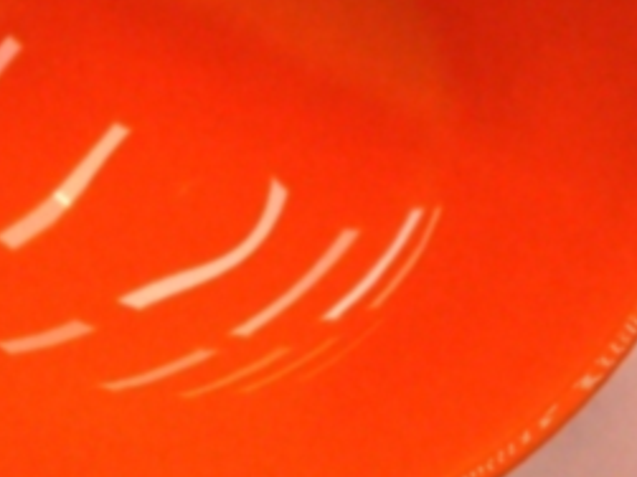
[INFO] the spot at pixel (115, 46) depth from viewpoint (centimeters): 14.3
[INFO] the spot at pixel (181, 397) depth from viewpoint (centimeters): 12.1
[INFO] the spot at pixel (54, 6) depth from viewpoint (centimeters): 14.0
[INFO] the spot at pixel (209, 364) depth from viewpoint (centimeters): 12.5
